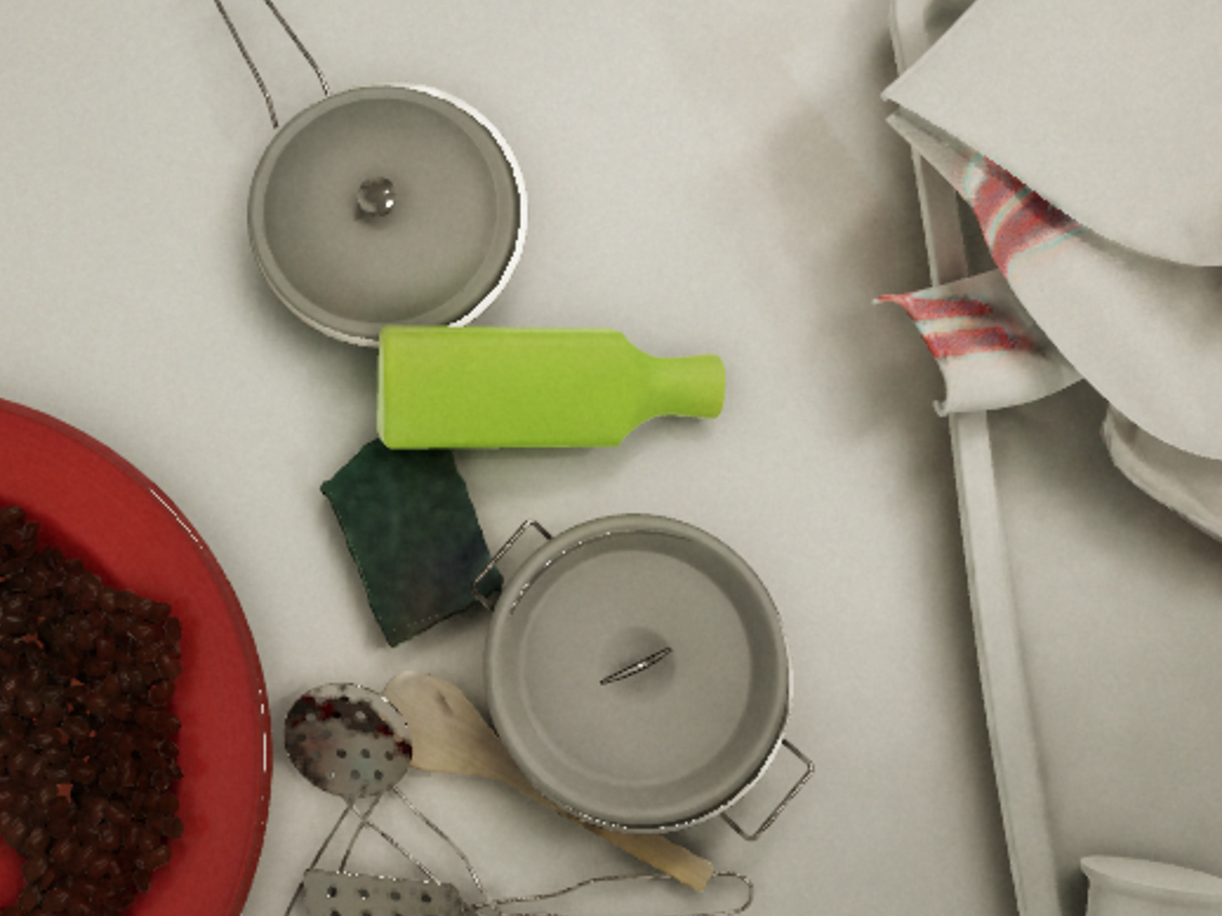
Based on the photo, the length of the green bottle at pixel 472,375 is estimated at 5 inches.
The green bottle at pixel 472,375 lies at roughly 17 inches from the camera.
